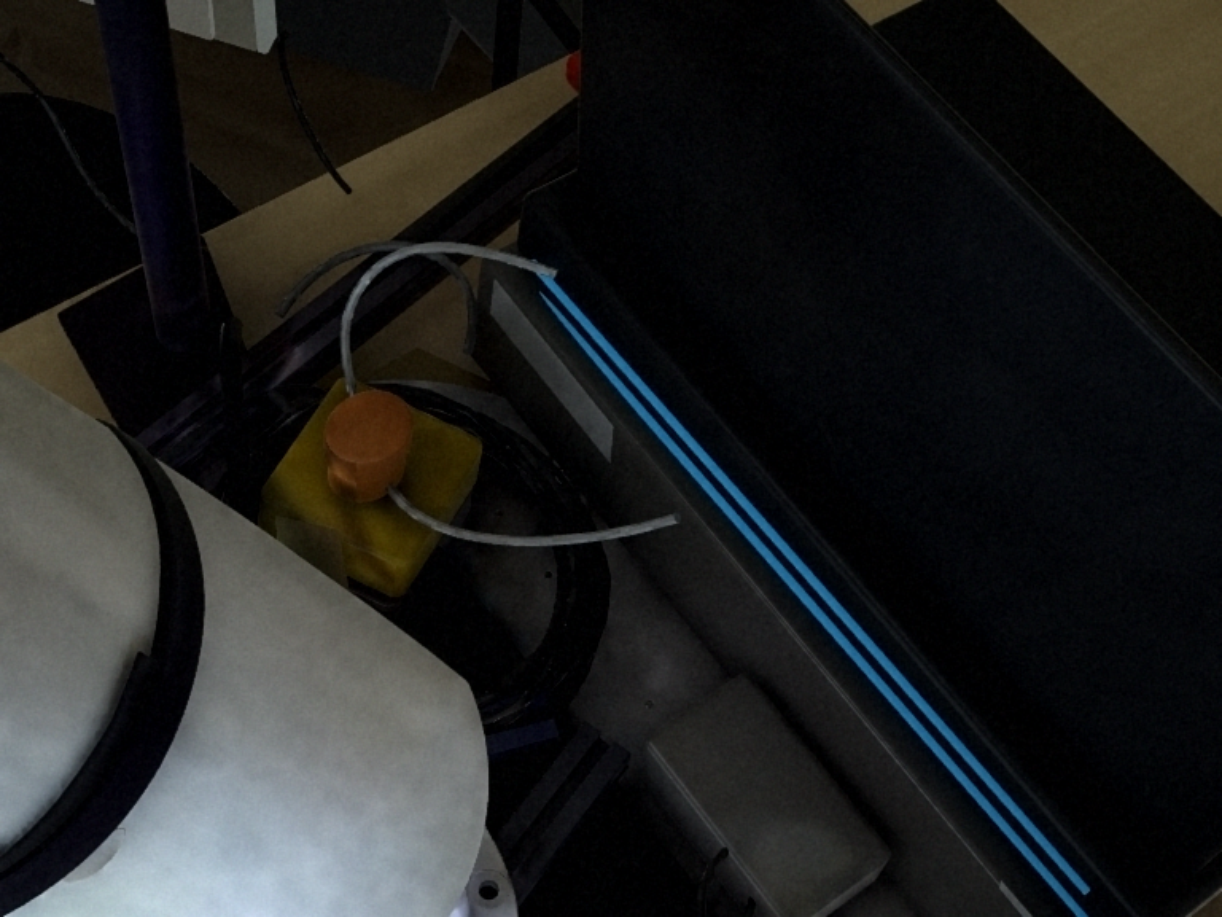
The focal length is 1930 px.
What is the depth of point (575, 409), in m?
0.904
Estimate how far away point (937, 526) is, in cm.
75.6
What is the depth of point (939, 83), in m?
0.952
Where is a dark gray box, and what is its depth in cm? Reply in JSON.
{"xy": [737, 752], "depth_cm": 84.9}
